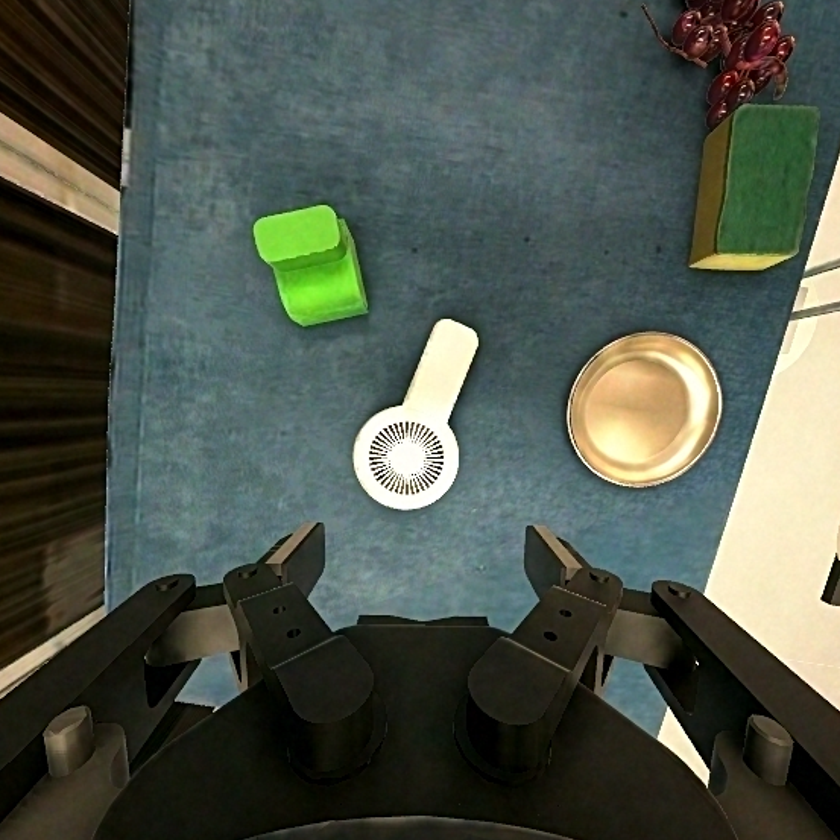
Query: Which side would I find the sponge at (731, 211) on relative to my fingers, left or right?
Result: Looks like right.
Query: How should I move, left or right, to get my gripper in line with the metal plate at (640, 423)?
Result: Right, that's it.
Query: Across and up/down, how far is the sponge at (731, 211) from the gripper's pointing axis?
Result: Move 0.241 m right and 0.207 m up.
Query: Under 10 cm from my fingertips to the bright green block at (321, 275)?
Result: no
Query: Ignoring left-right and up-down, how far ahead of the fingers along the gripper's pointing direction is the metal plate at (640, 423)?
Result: Roughly 0.170 m.
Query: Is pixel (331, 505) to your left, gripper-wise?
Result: yes
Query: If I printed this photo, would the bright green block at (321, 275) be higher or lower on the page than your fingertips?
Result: In the photo, the bright green block at (321, 275) appears higher than the fingertips.
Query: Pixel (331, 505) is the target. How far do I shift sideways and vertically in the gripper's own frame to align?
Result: It's 0.094 m left and 0.043 m down in the gripper's frame.
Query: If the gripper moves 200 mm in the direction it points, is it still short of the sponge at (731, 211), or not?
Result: no
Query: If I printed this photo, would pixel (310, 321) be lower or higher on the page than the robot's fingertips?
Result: Pixel (310, 321) is higher in the photo.
